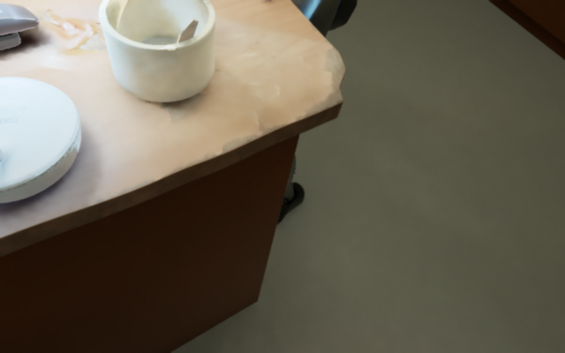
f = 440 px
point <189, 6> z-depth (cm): 44.3
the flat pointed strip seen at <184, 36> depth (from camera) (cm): 38.6
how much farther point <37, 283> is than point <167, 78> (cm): 7.2
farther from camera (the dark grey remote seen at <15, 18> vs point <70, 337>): point <70, 337>
